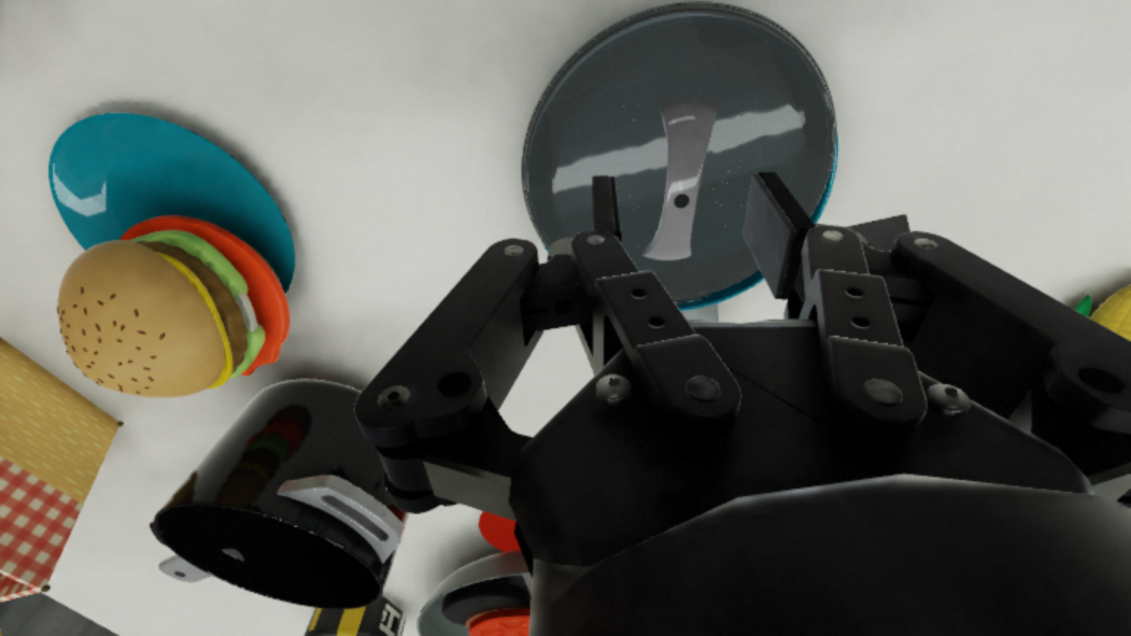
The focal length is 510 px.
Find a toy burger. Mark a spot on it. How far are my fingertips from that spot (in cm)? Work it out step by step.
Where the fingertips would meet: pixel (680, 201), depth ≈ 16.6 cm
Toy burger: pixel (175, 339), depth ≈ 19.9 cm
Ahead = object depth - fingertip depth = 19.9 - 16.6 = 3.3 cm
Right of the fingertips ≈ -18.8 cm
Down from the fingertips ≈ 4.6 cm
Straight-line distance = sqrt(ahead^2 + right^2 + down^2) = sqrt(3.3^2 + (-18.8)^2 + 4.6^2) = 19.6 cm
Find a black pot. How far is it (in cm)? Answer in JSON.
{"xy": [265, 529], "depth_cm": 30.8}
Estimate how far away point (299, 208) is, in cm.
23.3
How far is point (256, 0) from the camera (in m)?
0.18
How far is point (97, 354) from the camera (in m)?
0.20
